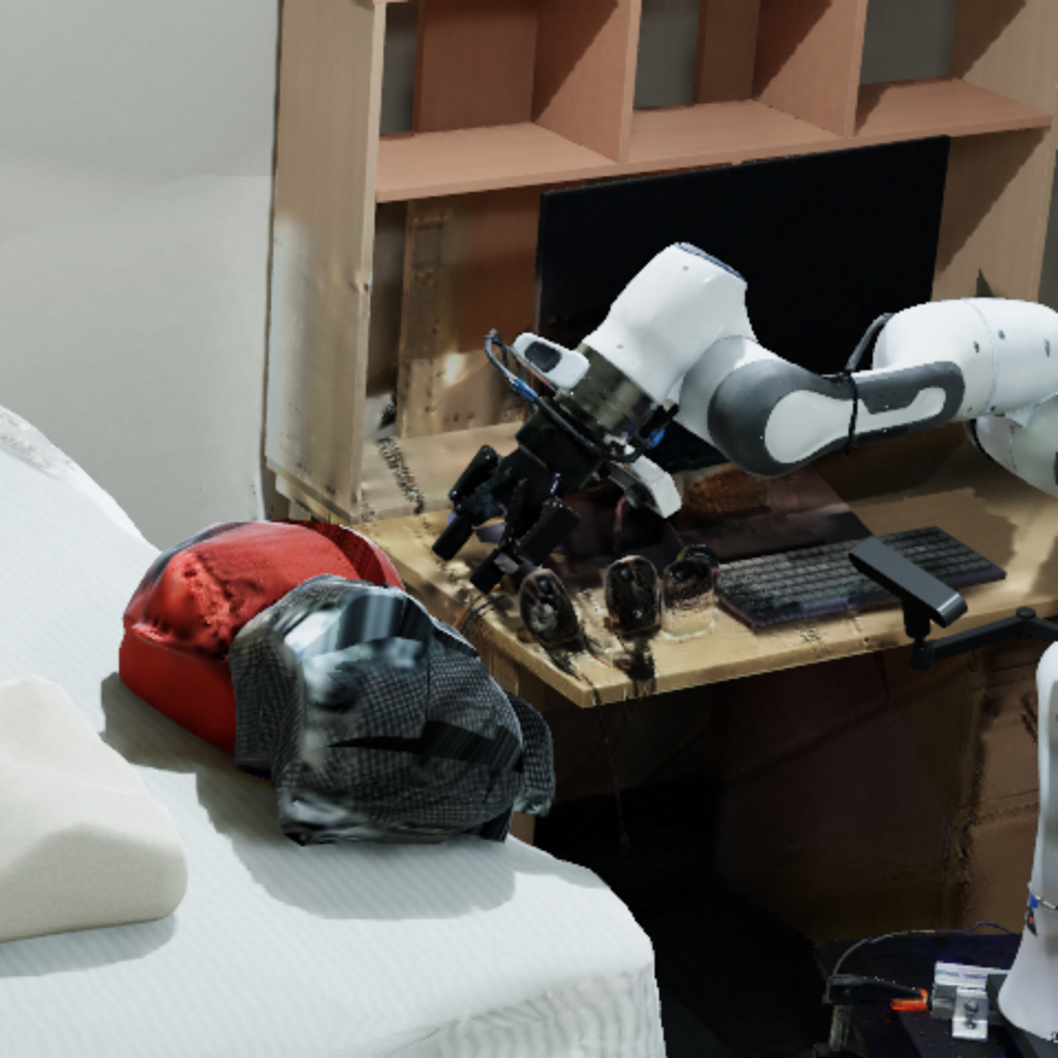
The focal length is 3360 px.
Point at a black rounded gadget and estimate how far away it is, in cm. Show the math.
Location: (684, 600)
Opposite edges: (621, 630), (700, 558)
Size in the image = √((700 − 621)² + (630 − 558)²) = 107 px
Actual size ≈ 14.0 cm
Distance from the camera = focal length × actual size / size in the image = 3360 × 14.0 / 107 = 439.6 cm
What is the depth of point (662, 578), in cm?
460.8
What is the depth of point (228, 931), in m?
2.731
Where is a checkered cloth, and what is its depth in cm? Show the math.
Location: (325, 666)
Opposite edges: (235, 710), (530, 707)
Size in the image = √((530 − 235)² + (710 − 707)²) = 295 px
Actual size ≈ 26.5 cm
Distance from the camera = focal length × actual size / size in the image = 3360 × 26.5 / 295 = 301.8 cm
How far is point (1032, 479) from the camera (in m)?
3.149
